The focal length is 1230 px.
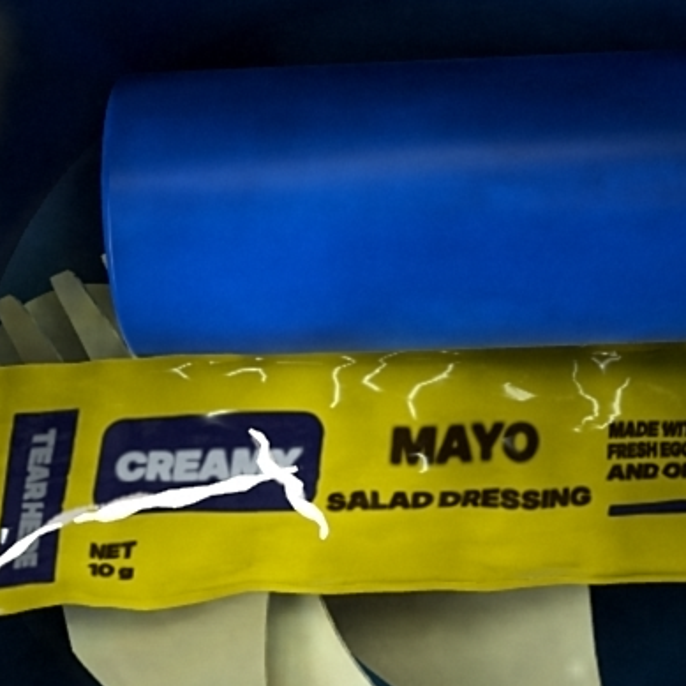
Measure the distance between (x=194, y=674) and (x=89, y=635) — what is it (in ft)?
0.046

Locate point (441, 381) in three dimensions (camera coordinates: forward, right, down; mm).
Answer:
(129, 10, 4)

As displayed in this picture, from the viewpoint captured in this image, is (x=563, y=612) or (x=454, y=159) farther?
(x=563, y=612)

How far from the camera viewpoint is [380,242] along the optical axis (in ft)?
0.378

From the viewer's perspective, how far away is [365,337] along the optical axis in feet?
0.404

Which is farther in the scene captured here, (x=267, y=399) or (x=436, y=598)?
(x=436, y=598)

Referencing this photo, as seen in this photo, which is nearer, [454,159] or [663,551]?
[454,159]

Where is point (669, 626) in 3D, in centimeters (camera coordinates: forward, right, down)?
(16.8, 4.4, 3.9)

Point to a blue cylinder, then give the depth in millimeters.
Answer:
[540, 214], 114 millimeters

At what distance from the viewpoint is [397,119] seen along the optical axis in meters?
0.116

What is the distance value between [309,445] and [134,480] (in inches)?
0.73

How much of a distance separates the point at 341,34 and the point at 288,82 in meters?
0.019

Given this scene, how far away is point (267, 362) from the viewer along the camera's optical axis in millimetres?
128

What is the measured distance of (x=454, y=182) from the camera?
114mm

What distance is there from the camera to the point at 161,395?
12.6cm

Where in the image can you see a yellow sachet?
[563, 447]

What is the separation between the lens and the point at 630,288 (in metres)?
0.117

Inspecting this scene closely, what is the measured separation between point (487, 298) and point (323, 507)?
29 millimetres

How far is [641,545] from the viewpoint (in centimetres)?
13.5
